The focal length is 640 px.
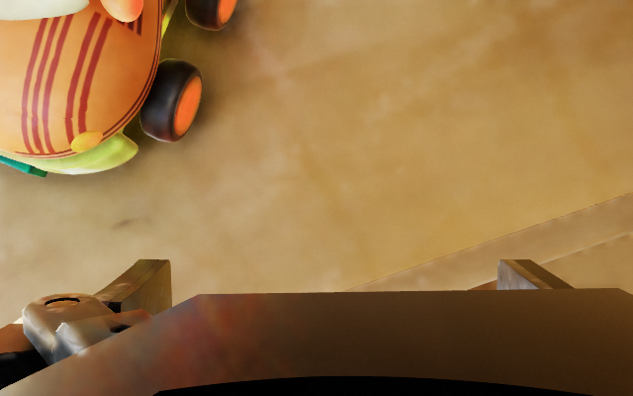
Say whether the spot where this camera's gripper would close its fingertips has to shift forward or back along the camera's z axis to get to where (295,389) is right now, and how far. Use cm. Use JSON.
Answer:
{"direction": "back", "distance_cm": 12.9}

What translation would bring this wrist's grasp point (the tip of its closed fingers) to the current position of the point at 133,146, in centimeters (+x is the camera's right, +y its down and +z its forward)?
(-6.7, -4.1, 6.3)

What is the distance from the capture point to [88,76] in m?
0.185

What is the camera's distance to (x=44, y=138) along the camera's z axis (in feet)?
0.630

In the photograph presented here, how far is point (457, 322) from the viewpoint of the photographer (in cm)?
2.1

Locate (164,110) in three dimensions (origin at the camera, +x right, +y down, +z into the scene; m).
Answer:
(-0.049, -0.029, 0.209)

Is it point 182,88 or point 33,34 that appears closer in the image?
point 33,34

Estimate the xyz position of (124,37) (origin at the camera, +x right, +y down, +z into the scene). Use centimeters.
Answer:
(-5.6, -4.7, 18.9)

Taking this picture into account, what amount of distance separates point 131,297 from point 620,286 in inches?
13.90

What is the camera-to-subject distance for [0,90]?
18.4cm

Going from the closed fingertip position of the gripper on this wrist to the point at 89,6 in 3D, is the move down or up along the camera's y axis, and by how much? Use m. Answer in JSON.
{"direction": "up", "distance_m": 0.077}

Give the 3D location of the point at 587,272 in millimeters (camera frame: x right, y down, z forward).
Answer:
(165, 46, 392)

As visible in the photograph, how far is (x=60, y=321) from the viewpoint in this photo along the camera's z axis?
93 millimetres

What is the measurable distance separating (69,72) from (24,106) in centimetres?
1.7

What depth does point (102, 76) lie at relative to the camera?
0.612ft

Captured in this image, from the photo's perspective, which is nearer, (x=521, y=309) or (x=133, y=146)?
(x=521, y=309)

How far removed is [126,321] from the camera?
8.1 centimetres

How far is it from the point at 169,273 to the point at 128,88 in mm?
73

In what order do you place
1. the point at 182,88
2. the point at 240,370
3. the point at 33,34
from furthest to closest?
the point at 182,88
the point at 33,34
the point at 240,370

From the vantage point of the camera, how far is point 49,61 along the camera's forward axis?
0.181 m

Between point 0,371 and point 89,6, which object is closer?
point 0,371

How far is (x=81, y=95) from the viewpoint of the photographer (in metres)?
0.186

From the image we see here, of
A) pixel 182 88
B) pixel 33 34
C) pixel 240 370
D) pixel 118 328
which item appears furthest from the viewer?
pixel 182 88

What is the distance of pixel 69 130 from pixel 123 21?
36 mm

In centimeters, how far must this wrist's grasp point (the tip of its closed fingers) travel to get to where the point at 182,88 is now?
9.2
